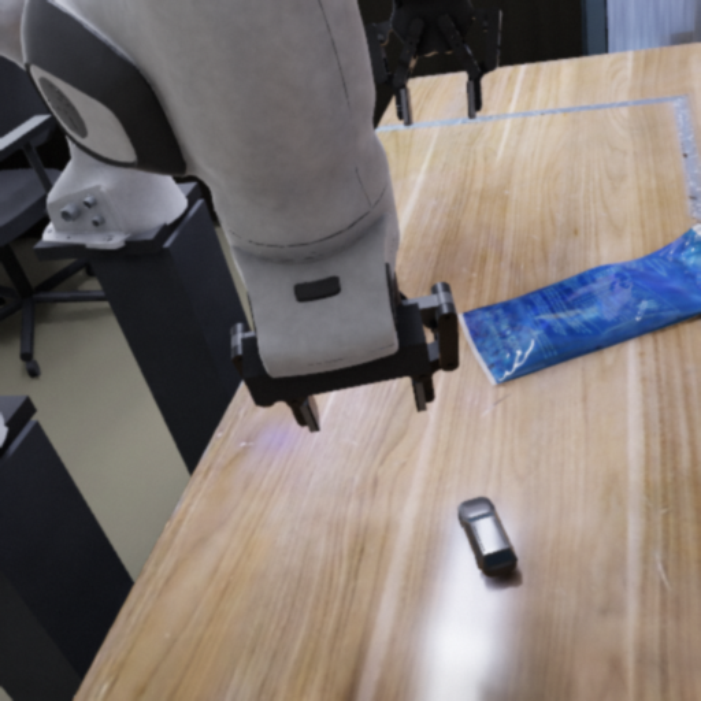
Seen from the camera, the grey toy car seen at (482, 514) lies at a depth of 25 inches.
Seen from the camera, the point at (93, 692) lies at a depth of 24 inches.
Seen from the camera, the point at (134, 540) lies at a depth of 77 inches.
